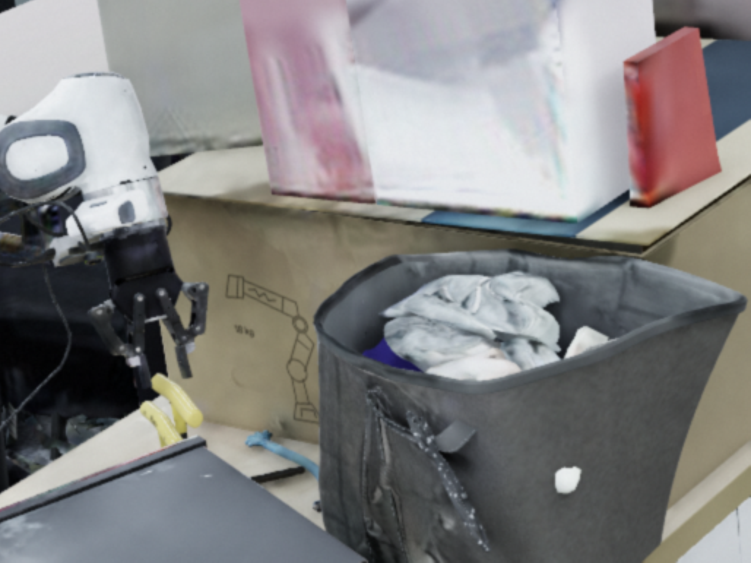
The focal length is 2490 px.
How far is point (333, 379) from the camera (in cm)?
263.7
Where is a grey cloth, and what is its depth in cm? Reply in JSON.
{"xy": [490, 306], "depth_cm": 271.2}
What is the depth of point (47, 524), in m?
2.355
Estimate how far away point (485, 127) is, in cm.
275.9
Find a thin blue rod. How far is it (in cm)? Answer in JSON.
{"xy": [273, 448], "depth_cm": 309.8}
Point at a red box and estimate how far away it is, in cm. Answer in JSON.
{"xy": [665, 103], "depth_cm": 273.2}
